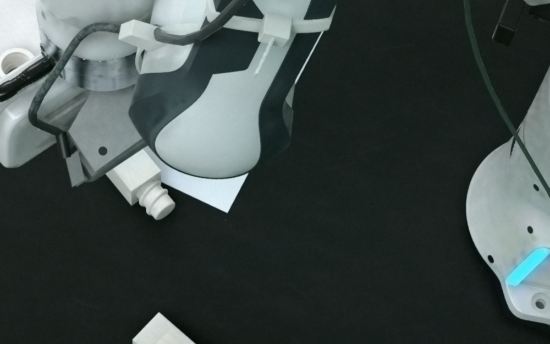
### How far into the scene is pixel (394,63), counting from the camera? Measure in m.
1.31

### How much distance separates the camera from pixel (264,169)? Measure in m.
1.27

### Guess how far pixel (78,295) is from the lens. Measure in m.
1.21

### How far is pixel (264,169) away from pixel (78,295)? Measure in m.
0.19

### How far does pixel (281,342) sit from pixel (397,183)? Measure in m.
0.17

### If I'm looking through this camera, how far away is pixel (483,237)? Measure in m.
1.21

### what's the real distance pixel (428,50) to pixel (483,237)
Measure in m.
0.19

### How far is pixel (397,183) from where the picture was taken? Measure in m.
1.27

